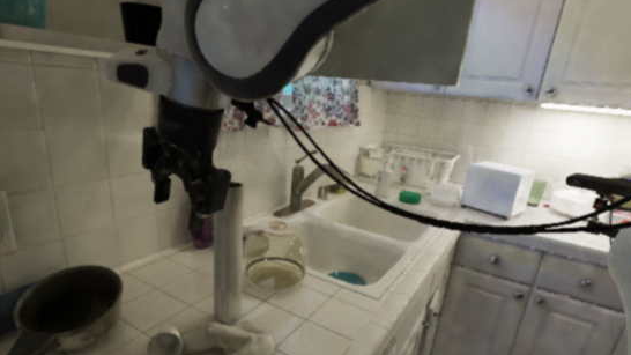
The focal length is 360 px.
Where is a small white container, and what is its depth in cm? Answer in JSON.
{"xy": [168, 347], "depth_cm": 64.7}
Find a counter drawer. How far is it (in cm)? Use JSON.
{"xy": [526, 258], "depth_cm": 142.4}
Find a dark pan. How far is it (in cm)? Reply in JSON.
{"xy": [78, 300], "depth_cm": 70.9}
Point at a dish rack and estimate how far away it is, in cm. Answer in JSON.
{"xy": [376, 162], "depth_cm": 189.7}
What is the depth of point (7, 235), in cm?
66.1
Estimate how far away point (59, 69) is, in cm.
67.4
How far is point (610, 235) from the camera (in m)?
0.898
